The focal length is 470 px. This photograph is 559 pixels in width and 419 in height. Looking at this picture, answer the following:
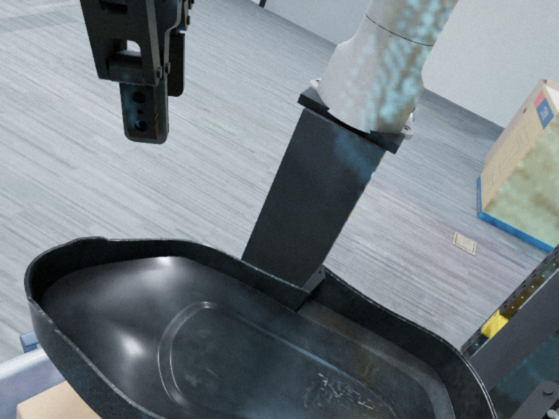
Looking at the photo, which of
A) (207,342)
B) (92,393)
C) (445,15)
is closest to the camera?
(92,393)

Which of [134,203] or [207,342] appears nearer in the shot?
[207,342]

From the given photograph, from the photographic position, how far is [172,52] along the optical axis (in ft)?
0.896

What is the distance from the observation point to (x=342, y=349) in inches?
13.76

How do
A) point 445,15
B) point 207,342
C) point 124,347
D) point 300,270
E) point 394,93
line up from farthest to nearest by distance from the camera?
point 300,270 → point 394,93 → point 445,15 → point 207,342 → point 124,347

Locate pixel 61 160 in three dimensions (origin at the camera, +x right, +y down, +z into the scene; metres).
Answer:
(-0.798, -0.180, 1.726)

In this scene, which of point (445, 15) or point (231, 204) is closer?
point (445, 15)

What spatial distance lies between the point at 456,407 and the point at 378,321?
93mm

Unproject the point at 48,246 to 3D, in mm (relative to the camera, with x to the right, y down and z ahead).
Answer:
(-690, 110, 1408)

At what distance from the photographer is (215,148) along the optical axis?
2.149 meters

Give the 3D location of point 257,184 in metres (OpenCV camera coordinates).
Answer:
(-0.096, -0.109, 2.043)

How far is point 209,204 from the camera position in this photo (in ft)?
5.992

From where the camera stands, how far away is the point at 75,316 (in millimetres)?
266

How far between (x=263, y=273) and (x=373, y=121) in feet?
1.451

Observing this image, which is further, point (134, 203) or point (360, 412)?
point (134, 203)

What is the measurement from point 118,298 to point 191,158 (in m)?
1.778

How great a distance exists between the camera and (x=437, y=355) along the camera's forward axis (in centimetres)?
37.2

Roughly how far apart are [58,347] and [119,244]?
0.074 m

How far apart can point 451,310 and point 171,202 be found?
115.2 cm

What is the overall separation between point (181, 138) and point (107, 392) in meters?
1.972

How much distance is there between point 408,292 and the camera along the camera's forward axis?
1.828 m

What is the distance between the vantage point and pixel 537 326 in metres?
0.784

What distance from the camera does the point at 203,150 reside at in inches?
82.74
